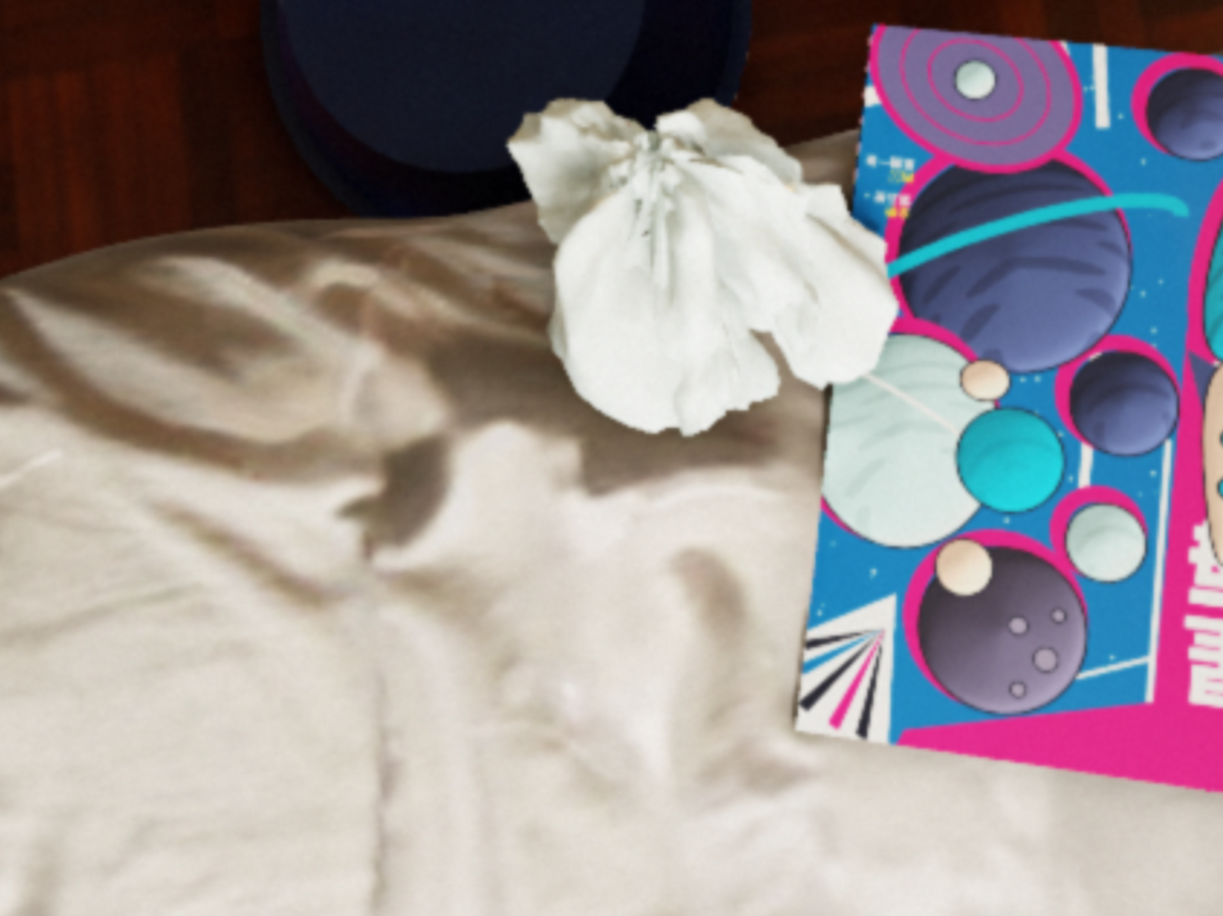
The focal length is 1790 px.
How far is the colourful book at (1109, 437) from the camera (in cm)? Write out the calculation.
Physical size ≈ 21.1 cm
Endpoints: (1074, 770), (1151, 49)
Apparent size = sqrt((1151 - 1074)^2 + (770 - 49)^2) = 725 px
Distance = focal length * physical size / apparent size = 1790 * 21.1 / 725 = 52.1 cm
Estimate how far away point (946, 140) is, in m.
0.533
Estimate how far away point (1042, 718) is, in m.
0.498
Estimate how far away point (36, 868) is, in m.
0.538
